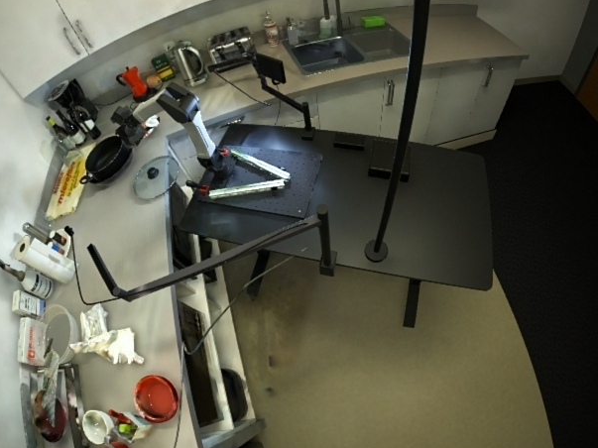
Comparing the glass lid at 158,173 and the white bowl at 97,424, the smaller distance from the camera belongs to the white bowl.
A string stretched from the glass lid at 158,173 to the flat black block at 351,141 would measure 854 mm.
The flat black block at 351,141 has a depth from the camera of 1186 mm.
